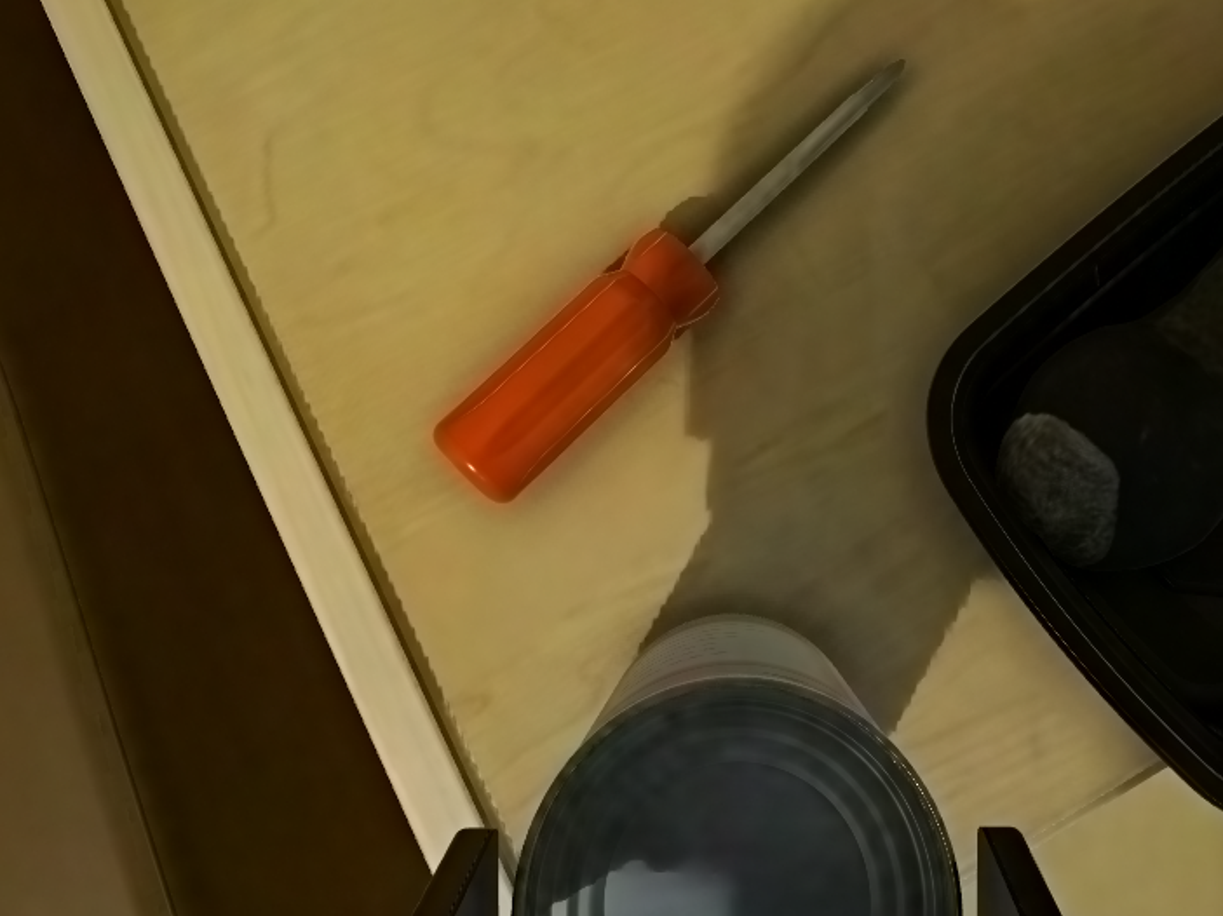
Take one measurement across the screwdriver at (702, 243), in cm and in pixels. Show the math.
Actual size ≈ 18.0 cm
Edge pixels: (461, 475), (891, 62)
Size in pixels = √((891 - 461)² + (475 - 62)²) = 596 px
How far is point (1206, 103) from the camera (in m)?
0.303
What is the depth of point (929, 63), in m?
0.304
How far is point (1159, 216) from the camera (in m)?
0.258
